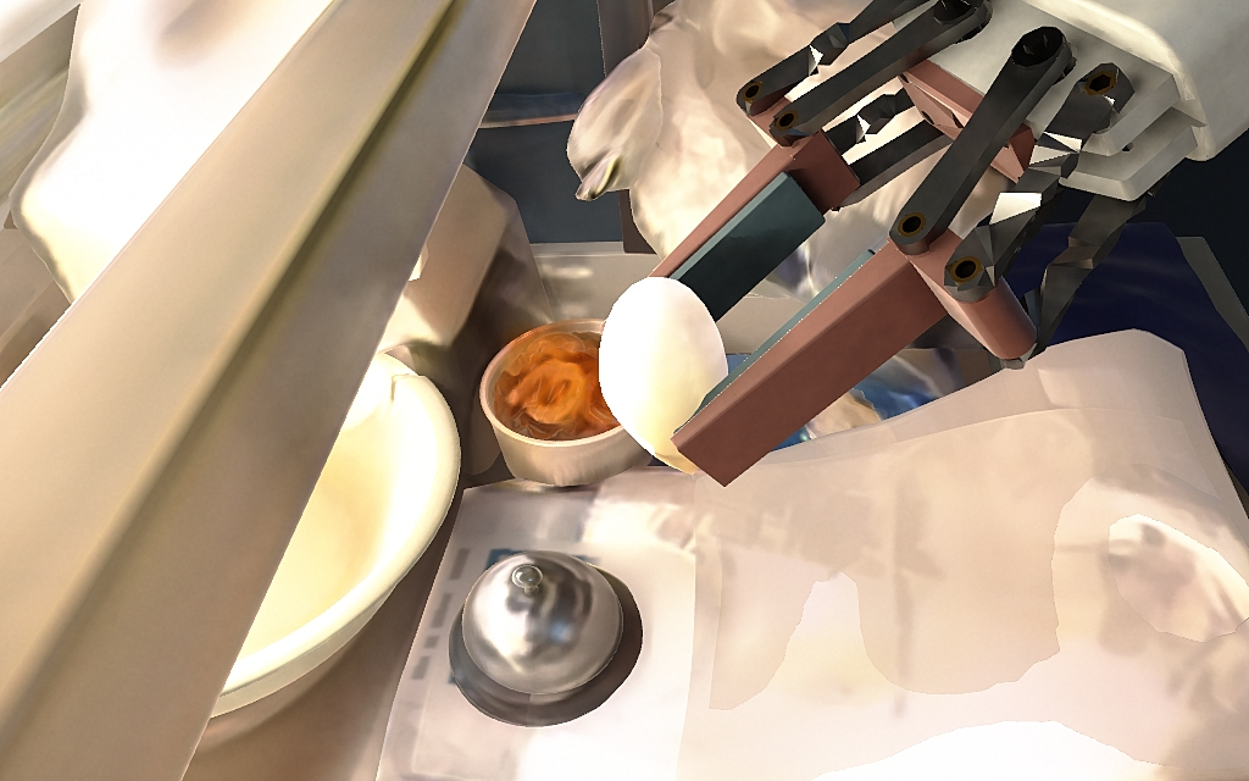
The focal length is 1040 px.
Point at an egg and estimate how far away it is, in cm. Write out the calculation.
Pixel: (673, 377)
Opposite edges: (637, 441), (686, 287)
Size in the image = √((686 - 637)² + (441 - 287)²) = 162 px
Actual size ≈ 3.7 cm
Depth = focal length · actual size / size in the image = 1040 · 3.7 / 162 = 23.8 cm
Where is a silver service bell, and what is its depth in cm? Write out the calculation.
Pixel: (525, 620)
Opposite edges: (461, 606), (626, 677)
Size in the image = √((626 - 461)² + (677 - 606)²) = 180 px
Actual size ≈ 7.5 cm
Depth = focal length · actual size / size in the image = 1040 · 7.5 / 180 = 43.3 cm
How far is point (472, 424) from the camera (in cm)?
55.4
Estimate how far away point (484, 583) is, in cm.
43.9
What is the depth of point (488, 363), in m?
0.565
